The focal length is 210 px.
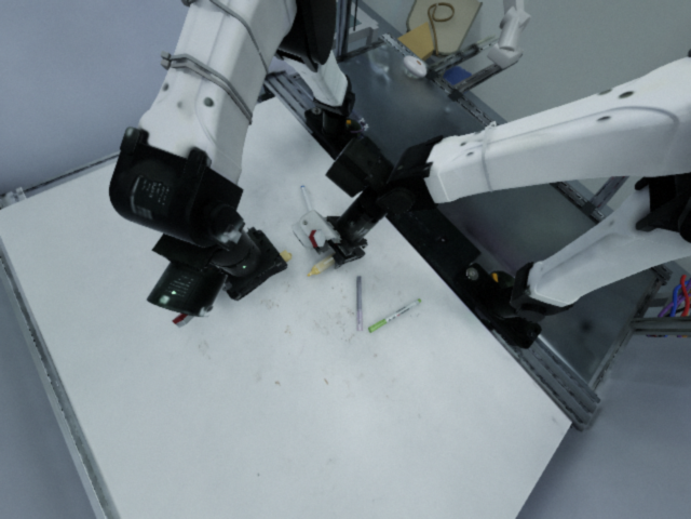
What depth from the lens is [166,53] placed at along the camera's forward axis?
0.523 feet

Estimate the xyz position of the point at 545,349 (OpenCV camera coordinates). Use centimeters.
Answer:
(47.1, 21.2, 49.6)

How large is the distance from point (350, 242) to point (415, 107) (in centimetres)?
62.1

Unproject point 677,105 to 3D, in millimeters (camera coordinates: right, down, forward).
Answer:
(200, -93, 127)

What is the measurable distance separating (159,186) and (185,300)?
112 millimetres

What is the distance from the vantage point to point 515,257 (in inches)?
21.95

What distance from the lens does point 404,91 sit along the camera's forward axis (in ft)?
2.36

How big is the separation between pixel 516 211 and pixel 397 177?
1.807 feet

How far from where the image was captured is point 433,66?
79.3 centimetres

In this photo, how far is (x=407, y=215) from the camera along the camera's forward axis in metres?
0.56

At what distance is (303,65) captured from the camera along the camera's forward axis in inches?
11.57

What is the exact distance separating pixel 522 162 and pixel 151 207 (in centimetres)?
31.4

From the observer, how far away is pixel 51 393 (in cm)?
37.9

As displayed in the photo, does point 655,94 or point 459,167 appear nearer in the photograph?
point 655,94

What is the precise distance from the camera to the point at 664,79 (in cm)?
13.9

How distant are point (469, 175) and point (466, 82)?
2.841 feet

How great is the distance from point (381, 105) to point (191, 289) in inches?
29.96

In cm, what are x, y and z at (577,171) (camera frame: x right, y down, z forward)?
(19.6, -7.4, 17.8)

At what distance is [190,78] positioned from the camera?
0.521 ft

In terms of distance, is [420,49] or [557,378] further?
[420,49]

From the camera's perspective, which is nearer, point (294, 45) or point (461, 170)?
point (461, 170)

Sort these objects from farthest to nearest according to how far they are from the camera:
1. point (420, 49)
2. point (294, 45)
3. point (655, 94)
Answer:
1. point (420, 49)
2. point (294, 45)
3. point (655, 94)

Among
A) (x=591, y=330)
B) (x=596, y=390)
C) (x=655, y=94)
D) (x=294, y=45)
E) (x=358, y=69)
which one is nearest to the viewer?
(x=655, y=94)
